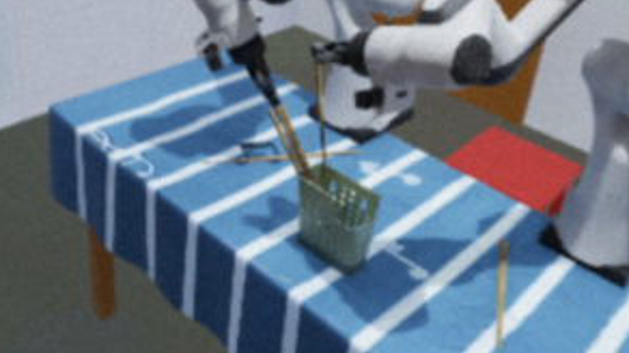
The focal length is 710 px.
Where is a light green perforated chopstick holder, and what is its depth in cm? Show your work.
Pixel: (326, 233)
Opposite edges: (299, 194), (372, 235)
Apparent span = √((372 − 299)² + (235 − 194)²) = 84 px
Actual span ≈ 14.4 cm
Distance = focal length × actual span ÷ apparent span = 710 × 14.4 ÷ 84 = 121.7 cm
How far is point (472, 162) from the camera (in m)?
1.987
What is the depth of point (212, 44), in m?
1.341
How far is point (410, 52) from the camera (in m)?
0.967
